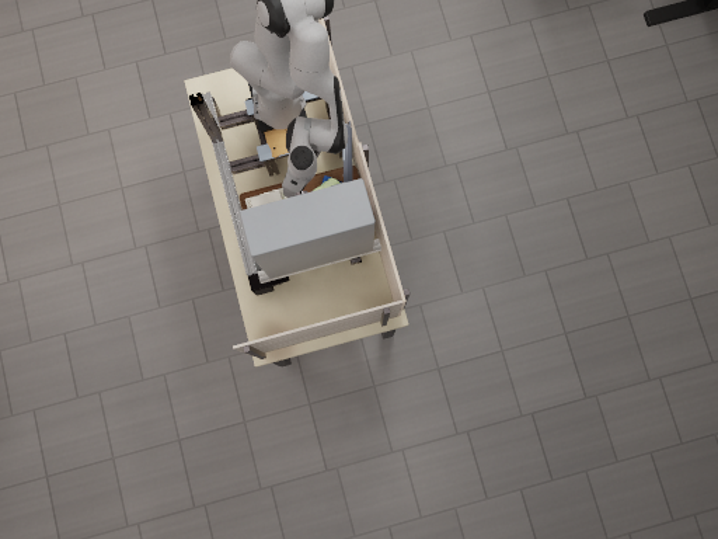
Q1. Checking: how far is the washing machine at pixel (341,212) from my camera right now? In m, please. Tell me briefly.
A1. Around 2.25 m.

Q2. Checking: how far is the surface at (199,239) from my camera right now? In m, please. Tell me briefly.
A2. Around 3.61 m.

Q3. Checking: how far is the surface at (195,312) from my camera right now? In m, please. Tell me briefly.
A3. Around 3.56 m.

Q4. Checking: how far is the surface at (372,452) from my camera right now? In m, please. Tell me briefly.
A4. Around 3.44 m.

